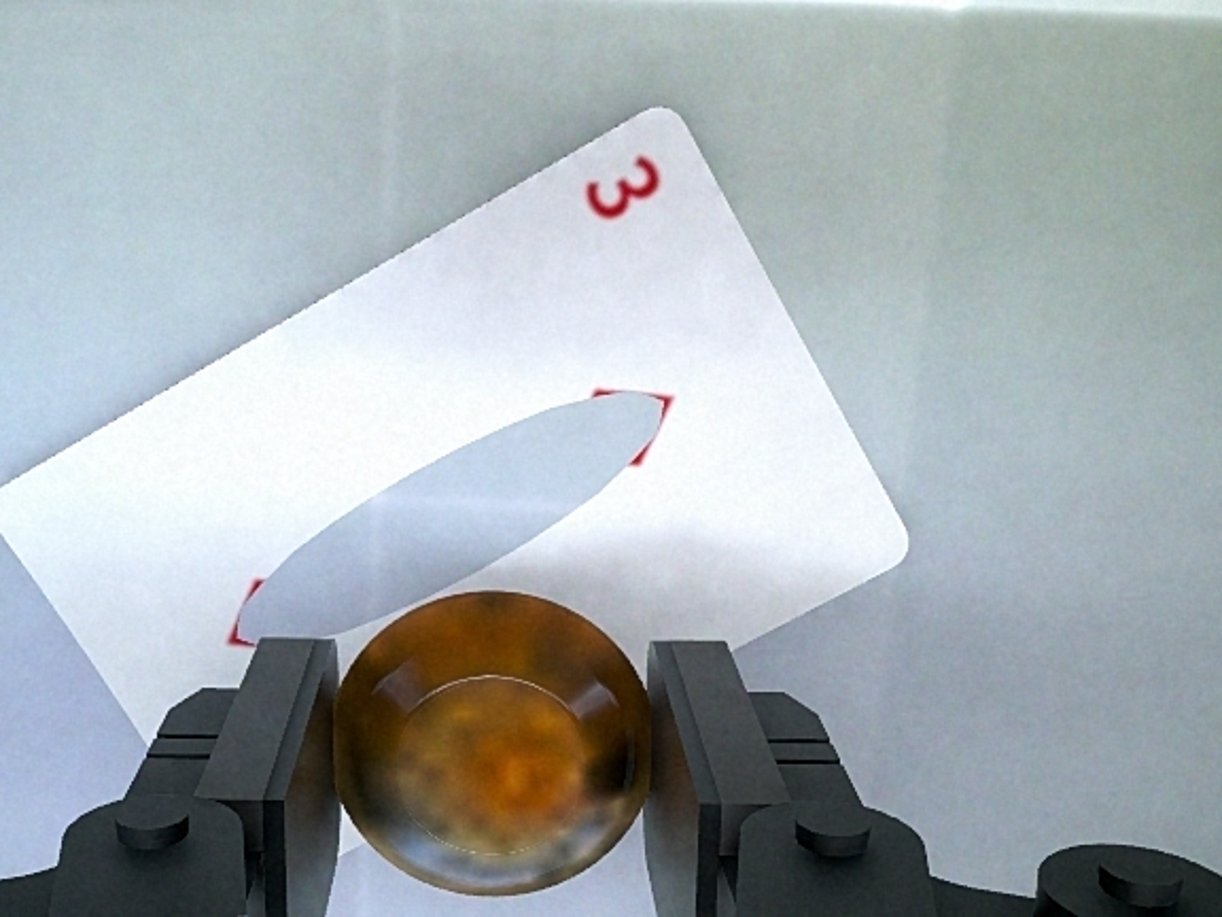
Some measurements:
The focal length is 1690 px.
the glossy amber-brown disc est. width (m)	0.029
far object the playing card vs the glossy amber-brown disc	playing card
